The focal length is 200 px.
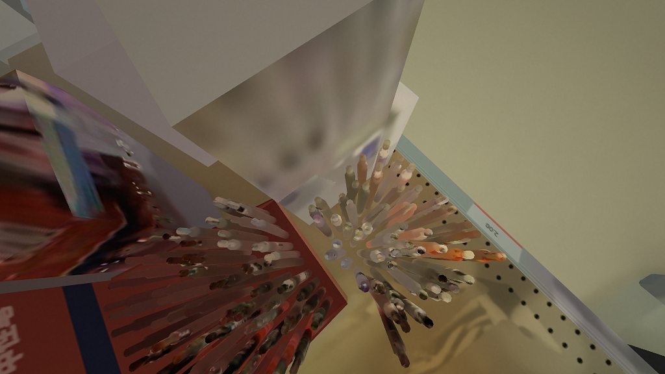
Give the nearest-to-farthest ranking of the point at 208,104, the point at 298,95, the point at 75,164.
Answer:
the point at 208,104
the point at 298,95
the point at 75,164

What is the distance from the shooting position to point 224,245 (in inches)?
6.35

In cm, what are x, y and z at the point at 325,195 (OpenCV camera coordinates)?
(-0.8, 1.0, 22.6)

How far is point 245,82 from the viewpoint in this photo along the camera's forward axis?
6.5 cm

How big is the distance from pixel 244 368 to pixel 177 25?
210 mm

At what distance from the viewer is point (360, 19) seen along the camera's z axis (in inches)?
2.94

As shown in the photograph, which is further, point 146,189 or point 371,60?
point 146,189

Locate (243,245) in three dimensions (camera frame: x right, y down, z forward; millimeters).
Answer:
(-81, 53, 185)

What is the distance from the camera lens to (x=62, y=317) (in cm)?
13.8

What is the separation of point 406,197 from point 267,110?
0.434 feet

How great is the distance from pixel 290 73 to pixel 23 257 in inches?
7.54

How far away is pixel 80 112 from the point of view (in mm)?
184

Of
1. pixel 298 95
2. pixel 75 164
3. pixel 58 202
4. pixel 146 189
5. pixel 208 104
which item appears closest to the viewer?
pixel 208 104

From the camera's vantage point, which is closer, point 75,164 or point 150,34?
point 150,34

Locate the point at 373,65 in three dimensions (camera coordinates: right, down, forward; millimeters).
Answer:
(21, -61, 102)

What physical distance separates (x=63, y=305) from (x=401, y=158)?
0.264 metres

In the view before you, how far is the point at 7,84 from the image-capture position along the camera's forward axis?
15.0cm

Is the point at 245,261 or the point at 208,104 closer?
the point at 208,104

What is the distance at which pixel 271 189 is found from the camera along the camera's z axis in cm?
13.3

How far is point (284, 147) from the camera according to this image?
0.106 m

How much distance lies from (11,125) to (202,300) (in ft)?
0.585

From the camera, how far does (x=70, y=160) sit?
143 mm
